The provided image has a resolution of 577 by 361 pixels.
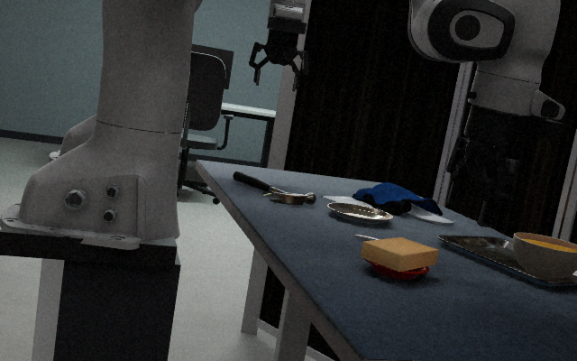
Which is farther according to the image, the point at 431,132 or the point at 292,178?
the point at 431,132

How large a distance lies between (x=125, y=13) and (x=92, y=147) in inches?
6.72

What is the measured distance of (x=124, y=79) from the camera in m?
0.728

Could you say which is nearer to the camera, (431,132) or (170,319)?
(170,319)

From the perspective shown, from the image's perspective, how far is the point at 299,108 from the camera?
2.233m

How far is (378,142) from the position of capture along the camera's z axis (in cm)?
200.1

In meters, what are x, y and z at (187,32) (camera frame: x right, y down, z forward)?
(-0.122, -0.179, 0.732)

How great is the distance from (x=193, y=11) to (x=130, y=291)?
0.354 metres

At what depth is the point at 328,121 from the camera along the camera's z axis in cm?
214.1

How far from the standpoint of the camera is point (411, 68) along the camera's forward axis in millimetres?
1916

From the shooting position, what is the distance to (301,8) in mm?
1452

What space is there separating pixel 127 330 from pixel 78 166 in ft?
0.710

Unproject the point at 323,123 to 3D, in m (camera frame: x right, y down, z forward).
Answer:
(0.124, -0.205, 2.158)

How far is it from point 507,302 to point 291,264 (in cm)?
30.2

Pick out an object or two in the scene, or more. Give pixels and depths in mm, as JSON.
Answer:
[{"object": "hammer", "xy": [258, 183], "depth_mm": 1387}, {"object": "metal tray", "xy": [497, 246], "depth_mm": 1194}, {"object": "bowl", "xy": [548, 254], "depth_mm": 964}, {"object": "yellow sponge", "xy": [402, 252], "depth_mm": 847}, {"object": "white rounded slab", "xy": [414, 210], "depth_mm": 1420}, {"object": "red plate", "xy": [412, 275], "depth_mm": 852}]

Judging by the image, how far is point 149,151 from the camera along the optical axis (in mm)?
748

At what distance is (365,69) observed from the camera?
203.5 cm

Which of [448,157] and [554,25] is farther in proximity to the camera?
[448,157]
